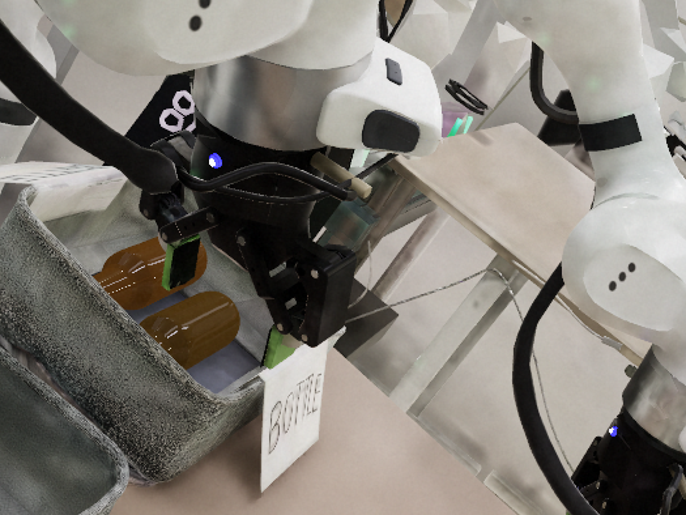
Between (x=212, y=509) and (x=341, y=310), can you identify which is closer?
(x=341, y=310)

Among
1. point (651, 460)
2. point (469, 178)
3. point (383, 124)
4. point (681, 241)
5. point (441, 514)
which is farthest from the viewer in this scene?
point (469, 178)

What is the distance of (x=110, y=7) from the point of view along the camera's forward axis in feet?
1.19

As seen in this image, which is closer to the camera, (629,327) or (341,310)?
(341,310)

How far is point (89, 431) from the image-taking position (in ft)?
1.83

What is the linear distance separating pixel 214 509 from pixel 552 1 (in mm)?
438

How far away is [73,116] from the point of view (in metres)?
0.43

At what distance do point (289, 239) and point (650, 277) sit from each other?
27.4cm

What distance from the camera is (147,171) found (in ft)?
1.41

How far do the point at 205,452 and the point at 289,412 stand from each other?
0.08 m

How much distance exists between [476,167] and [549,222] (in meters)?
0.19

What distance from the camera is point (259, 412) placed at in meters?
0.81

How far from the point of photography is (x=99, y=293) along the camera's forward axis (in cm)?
67.1

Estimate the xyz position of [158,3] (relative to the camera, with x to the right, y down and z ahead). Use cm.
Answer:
(-6.9, -9.5, 36.6)

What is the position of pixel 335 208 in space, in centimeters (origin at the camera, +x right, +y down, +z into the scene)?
(-1.5, -9.1, 180.6)

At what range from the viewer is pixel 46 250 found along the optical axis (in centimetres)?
68.4

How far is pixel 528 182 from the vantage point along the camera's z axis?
2257mm
